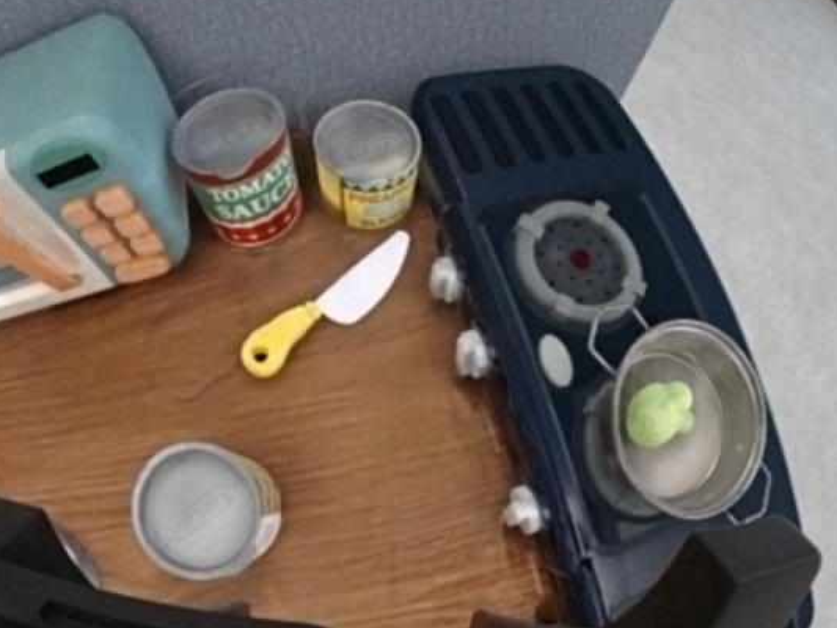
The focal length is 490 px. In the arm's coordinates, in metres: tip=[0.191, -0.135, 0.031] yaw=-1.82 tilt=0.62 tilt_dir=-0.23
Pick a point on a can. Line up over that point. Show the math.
Can: at (264, 482)
Spot straight below the gripper: (364, 568)
Offset right in the picture: about -0.053 m
Offset up in the picture: about 0.045 m
Picture right, in the arm's axes = (cos(yaw), sin(yaw)) = (cos(-1.82), sin(-1.82)) = (-0.247, -0.969)
Picture up, in the arm's axes = (-sin(yaw), cos(yaw)) = (0.969, -0.247)
Move = offset right * picture right + offset up * picture up = -0.053 * (-0.247, -0.969) + 0.045 * (0.969, -0.247) = (0.057, 0.040) m
Goal = tip + move = (0.191, -0.135) + (0.057, 0.040) = (0.248, -0.095) m
Distance to move = sqrt(0.057^2 + 0.040^2) = 0.070 m
Lined up already (within 0.02 m)? 0.070 >= 0.02, so no
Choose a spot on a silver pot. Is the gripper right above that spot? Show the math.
Silver pot: at (720, 382)
Spot straight below the gripper: (364, 568)
Offset right in the picture: about 0.194 m
Offset up in the picture: about 0.097 m
Picture right, in the arm's axes = (cos(yaw), sin(yaw)) = (cos(-1.82), sin(-1.82)) = (-0.247, -0.969)
Picture up, in the arm's axes = (-sin(yaw), cos(yaw)) = (0.969, -0.247)
Move = offset right * picture right + offset up * picture up = 0.194 * (-0.247, -0.969) + 0.097 * (0.969, -0.247) = (0.046, -0.212) m
Goal = tip + move = (0.191, -0.135) + (0.046, -0.212) = (0.237, -0.347) m
Distance to move = sqrt(0.046^2 + (-0.212)^2) = 0.217 m
Lined up (within 0.02 m)? 0.217 >= 0.02, so no
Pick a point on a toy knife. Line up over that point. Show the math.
Toy knife: at (291, 325)
Spot straight below the gripper: (364, 568)
Offset right in the picture: about -0.048 m
Offset up in the picture: about 0.136 m
Picture right, in the arm's axes = (cos(yaw), sin(yaw)) = (cos(-1.82), sin(-1.82)) = (-0.247, -0.969)
Picture up, in the arm's axes = (-sin(yaw), cos(yaw)) = (0.969, -0.247)
Move = offset right * picture right + offset up * picture up = -0.048 * (-0.247, -0.969) + 0.136 * (0.969, -0.247) = (0.144, 0.013) m
Goal = tip + move = (0.191, -0.135) + (0.144, 0.013) = (0.335, -0.122) m
Distance to move = sqrt(0.144^2 + 0.013^2) = 0.145 m
Lined up already (within 0.02 m)? 0.145 >= 0.02, so no
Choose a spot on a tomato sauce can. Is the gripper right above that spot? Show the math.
Tomato sauce can: at (242, 212)
Spot straight below the gripper: (364, 568)
Offset right in the picture: about -0.080 m
Offset up in the picture: about 0.196 m
Picture right, in the arm's axes = (cos(yaw), sin(yaw)) = (cos(-1.82), sin(-1.82)) = (-0.247, -0.969)
Picture up, in the arm's axes = (-sin(yaw), cos(yaw)) = (0.969, -0.247)
Move = offset right * picture right + offset up * picture up = -0.080 * (-0.247, -0.969) + 0.196 * (0.969, -0.247) = (0.210, 0.029) m
Goal = tip + move = (0.191, -0.135) + (0.210, 0.029) = (0.401, -0.106) m
Distance to move = sqrt(0.210^2 + 0.029^2) = 0.212 m
Lined up (within 0.02 m)? 0.212 >= 0.02, so no
